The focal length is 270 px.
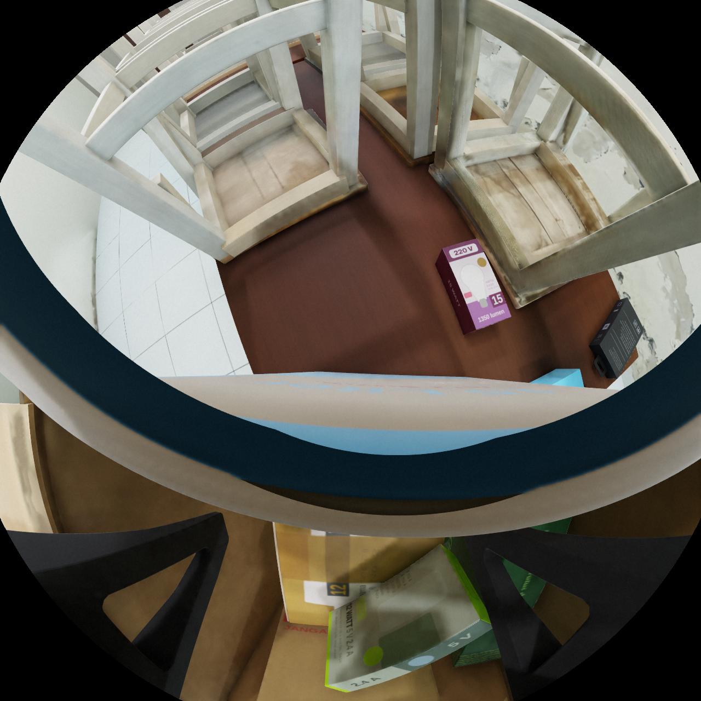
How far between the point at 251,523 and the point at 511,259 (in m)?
0.500

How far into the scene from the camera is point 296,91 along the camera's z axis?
15.39 inches

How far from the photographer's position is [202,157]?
1.482ft

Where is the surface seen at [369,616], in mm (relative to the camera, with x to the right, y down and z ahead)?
(13, 179, 116)

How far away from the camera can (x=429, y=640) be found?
75 millimetres

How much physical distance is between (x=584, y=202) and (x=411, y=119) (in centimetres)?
39.4

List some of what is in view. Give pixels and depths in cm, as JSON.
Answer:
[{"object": "dark grey box", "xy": [609, 339], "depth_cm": 34.9}, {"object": "wooden seat", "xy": [288, 185], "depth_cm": 46.7}]

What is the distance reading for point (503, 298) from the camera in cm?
35.6

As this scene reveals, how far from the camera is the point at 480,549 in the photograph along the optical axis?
64mm

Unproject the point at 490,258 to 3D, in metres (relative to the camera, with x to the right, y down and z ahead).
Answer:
(0.253, -0.166, 0.420)

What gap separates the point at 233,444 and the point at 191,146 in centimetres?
70.8

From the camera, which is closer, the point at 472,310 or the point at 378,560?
the point at 378,560

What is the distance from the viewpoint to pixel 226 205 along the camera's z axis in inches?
19.09

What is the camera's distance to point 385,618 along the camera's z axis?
108 mm

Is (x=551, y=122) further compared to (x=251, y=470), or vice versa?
(x=551, y=122)

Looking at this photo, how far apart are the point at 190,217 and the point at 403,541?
467 millimetres

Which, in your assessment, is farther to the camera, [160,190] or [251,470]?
[160,190]

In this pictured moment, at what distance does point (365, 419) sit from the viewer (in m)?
0.047
